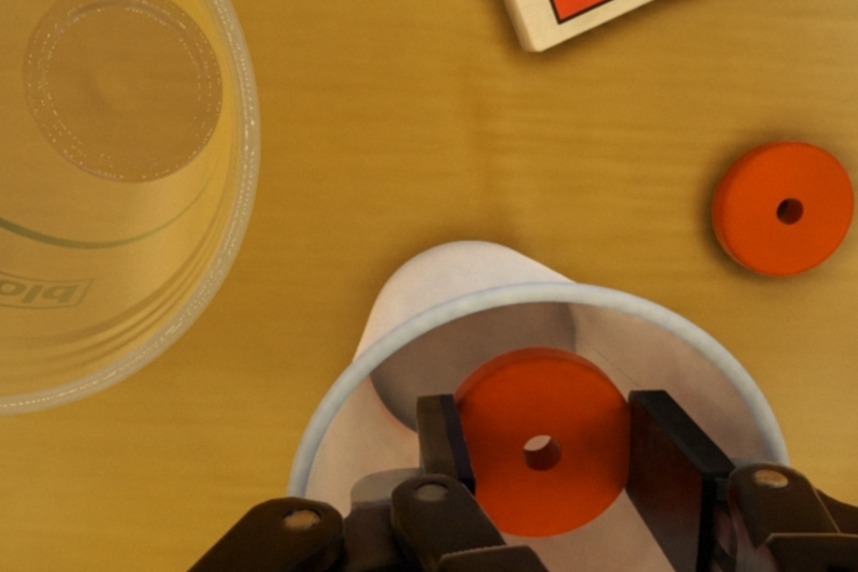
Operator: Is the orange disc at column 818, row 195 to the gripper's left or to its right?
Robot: right
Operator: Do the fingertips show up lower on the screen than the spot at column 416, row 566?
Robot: no
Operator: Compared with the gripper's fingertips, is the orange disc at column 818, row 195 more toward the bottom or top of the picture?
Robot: top
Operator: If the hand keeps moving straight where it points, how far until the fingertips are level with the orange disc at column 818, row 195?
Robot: 7.7 cm
